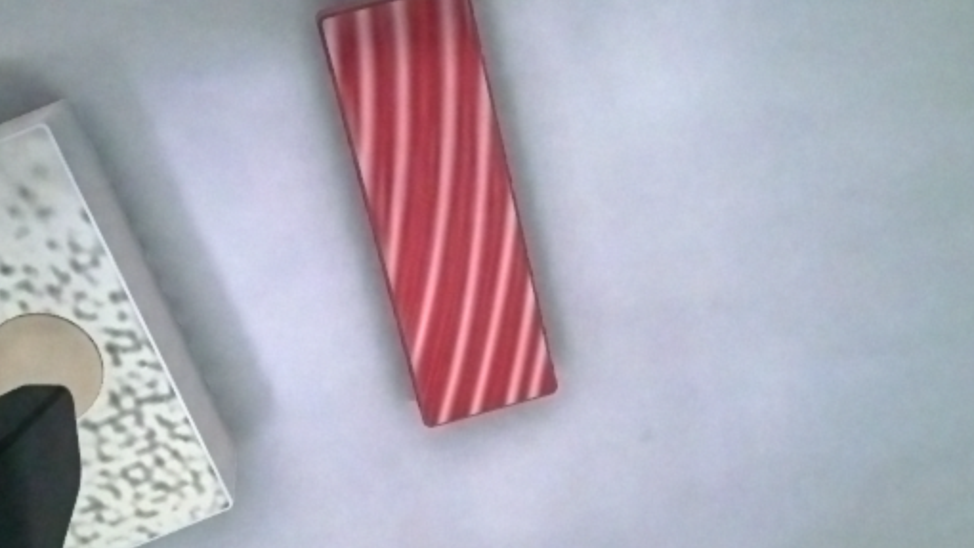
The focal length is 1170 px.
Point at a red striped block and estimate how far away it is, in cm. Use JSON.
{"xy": [411, 37], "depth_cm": 18.9}
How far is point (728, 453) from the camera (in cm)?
23.0
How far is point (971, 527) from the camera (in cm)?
24.2
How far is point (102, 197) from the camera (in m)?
0.189
